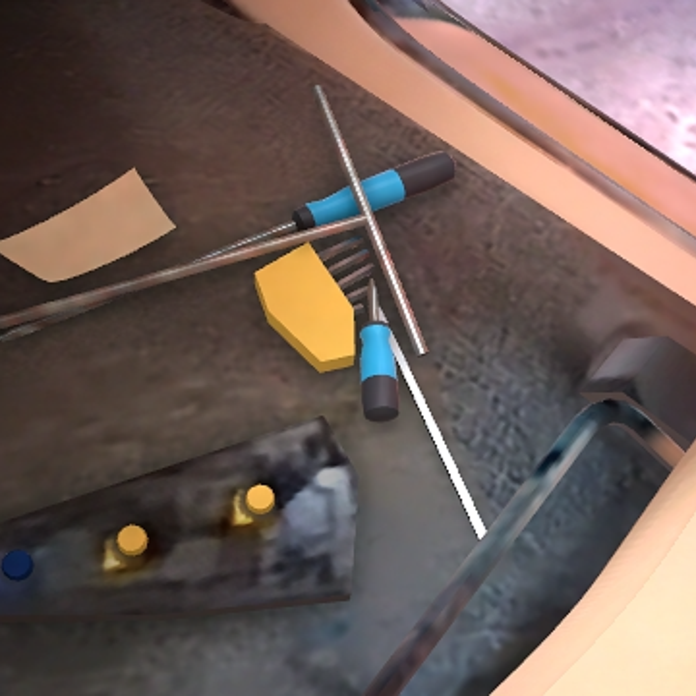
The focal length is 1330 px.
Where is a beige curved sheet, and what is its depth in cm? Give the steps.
Location: (116, 223)
Edges: (23, 267), (154, 198)
Apparent span = sqrt((154 - 23)^2 + (267 - 198)^2) = 148 px
True span ≈ 8.6 cm
Distance = focal length * true span / apparent span = 1330 * 8.6 / 148 = 77.3 cm
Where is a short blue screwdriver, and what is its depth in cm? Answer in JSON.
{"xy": [372, 337], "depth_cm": 75.4}
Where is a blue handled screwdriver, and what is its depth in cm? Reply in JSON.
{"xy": [437, 165], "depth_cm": 81.7}
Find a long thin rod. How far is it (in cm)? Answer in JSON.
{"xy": [445, 453], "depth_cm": 74.3}
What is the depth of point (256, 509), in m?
0.69
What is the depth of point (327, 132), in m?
0.80
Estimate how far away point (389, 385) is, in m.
0.74
